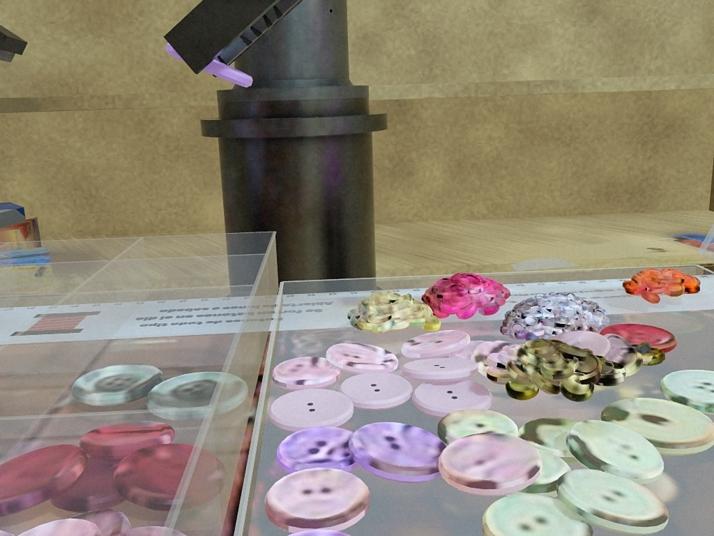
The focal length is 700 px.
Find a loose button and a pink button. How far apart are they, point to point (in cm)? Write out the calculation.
Loose button: at (618, 457), depth ≈ 16.3 cm
Pink button: at (458, 366), depth ≈ 21.8 cm
Gap in the image plane ≈ 3.2 cm
Depth gap = 21.8 - 16.3 = 5.5 cm
Distance = √(gap in the image plane² + depth gap²) = √(3.2² + 5.5²) = 6.4 cm
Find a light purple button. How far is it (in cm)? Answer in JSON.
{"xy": [237, 77], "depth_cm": 18.9}
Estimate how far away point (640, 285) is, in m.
0.289
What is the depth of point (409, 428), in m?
0.180
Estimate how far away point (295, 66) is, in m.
0.569
